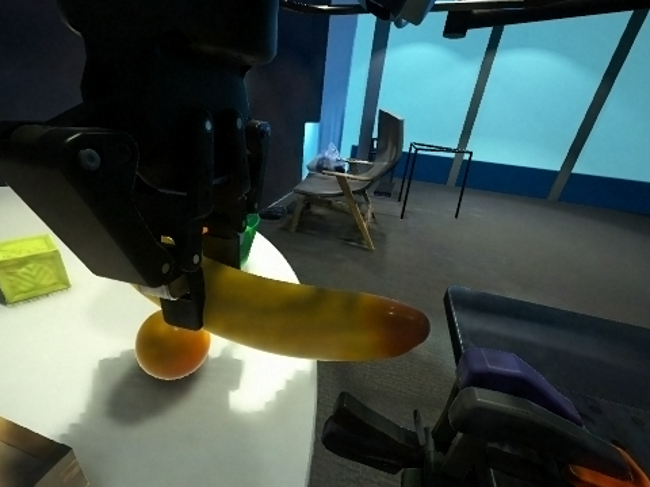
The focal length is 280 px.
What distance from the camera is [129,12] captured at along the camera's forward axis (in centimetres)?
7.6

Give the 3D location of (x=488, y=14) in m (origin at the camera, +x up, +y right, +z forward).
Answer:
(0.320, 0.226, 0.399)

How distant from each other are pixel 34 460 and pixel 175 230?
0.144 meters

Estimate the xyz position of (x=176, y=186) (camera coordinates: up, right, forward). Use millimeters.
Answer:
(23, -60, 111)

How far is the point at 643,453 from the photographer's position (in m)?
0.185

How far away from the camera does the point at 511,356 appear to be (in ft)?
0.621

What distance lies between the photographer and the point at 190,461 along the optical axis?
18.8 centimetres

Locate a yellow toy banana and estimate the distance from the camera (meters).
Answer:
[366, 337], 0.118 meters

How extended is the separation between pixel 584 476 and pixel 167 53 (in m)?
0.279

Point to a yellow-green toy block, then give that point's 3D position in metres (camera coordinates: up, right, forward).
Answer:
[25, 273], at (-0.033, -0.330, 0.295)

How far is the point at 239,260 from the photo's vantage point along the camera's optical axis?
0.566ft

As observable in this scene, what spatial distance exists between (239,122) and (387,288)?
171.9cm

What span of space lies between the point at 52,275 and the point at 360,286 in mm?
1553

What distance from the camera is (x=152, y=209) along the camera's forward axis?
11.4 centimetres

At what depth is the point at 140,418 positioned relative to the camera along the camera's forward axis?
209 millimetres

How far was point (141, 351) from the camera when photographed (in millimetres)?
219

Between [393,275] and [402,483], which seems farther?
[393,275]

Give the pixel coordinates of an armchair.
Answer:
(344,183)

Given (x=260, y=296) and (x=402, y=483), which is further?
(x=402, y=483)
